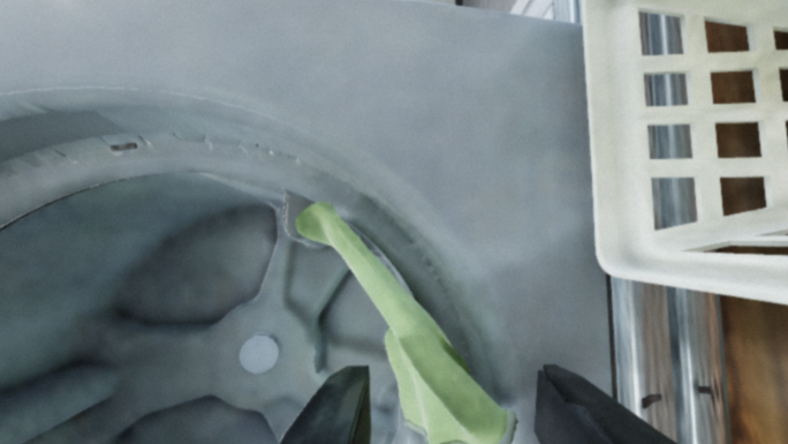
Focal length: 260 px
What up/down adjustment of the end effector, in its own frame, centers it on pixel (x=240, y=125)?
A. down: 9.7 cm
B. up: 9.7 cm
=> B
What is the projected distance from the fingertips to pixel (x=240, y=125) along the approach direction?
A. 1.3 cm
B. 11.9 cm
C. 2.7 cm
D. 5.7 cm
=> A
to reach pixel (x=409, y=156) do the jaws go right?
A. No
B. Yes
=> A
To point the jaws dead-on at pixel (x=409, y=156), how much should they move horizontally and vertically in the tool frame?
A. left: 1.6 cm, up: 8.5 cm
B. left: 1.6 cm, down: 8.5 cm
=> A
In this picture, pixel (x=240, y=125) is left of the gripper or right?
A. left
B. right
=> A
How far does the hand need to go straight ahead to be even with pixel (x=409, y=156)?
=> 1.4 cm
